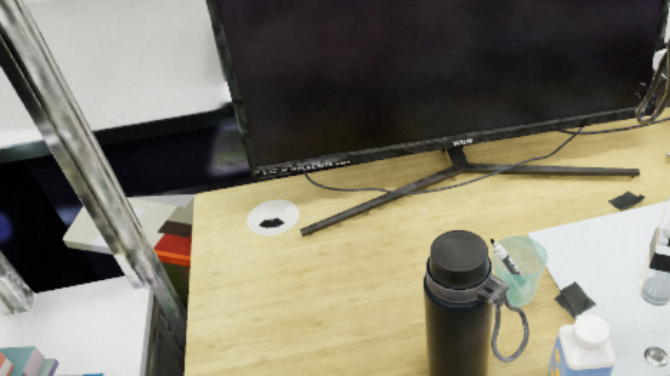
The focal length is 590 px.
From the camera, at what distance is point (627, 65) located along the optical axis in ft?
3.20

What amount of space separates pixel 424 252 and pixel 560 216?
24.3 centimetres

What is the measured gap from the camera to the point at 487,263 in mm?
613

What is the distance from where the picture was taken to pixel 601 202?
3.167 feet

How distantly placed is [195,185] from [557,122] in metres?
1.04

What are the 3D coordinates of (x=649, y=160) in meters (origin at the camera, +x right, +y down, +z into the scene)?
(0.582, -0.052, 1.029)

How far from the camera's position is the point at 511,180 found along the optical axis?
1.04m

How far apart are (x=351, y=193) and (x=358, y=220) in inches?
2.93

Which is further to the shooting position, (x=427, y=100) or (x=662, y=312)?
(x=427, y=100)

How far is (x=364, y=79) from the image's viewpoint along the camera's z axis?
959 mm

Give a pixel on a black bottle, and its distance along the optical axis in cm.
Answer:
(467, 335), 65.2 cm

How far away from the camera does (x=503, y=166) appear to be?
3.432 feet

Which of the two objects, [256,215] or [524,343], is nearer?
[524,343]

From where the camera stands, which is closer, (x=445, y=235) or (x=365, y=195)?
(x=445, y=235)

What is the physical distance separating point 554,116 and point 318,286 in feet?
1.67

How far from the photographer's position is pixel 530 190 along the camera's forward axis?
101.2 cm

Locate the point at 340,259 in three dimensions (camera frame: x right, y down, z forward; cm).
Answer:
(1.0, 11.7, 95.2)

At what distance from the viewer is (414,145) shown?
101.5 centimetres
